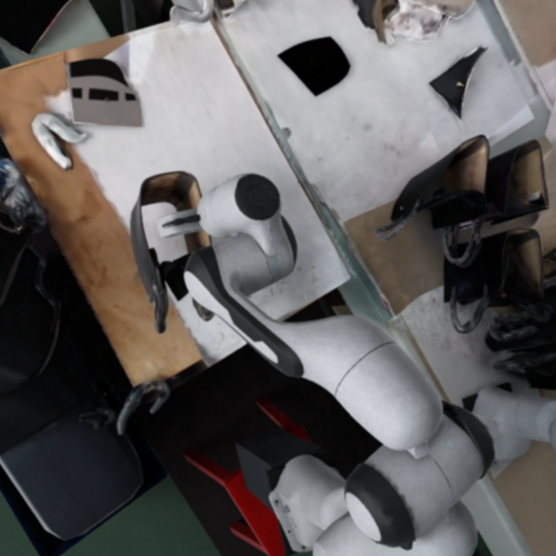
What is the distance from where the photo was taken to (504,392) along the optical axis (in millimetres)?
1396

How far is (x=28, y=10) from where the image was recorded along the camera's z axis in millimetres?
1216

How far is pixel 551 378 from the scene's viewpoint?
148.3 centimetres

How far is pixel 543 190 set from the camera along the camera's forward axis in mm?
1362

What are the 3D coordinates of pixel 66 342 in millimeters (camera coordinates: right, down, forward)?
(-501, 155, 1195)

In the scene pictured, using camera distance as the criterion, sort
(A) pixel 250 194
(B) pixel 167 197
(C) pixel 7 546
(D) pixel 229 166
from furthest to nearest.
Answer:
1. (C) pixel 7 546
2. (D) pixel 229 166
3. (B) pixel 167 197
4. (A) pixel 250 194

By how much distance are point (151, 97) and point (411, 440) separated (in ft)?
3.349

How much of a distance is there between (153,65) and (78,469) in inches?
39.13

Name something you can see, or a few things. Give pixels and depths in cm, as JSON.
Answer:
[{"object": "flat grey black panel", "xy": [97, 84], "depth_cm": 119.2}, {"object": "black tote bag", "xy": [442, 194], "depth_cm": 123.7}]

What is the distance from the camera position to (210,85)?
1300mm

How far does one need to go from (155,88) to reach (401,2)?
0.806 meters

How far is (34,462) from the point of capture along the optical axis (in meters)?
1.160

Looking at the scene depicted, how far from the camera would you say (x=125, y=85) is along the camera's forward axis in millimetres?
1216

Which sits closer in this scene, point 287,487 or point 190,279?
point 190,279

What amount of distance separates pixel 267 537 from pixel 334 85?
1336 millimetres

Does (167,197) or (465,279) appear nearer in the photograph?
(167,197)

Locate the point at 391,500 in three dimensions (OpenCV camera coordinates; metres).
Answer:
(0.135, 0.265, 0.594)

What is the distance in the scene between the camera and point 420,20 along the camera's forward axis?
1527 mm
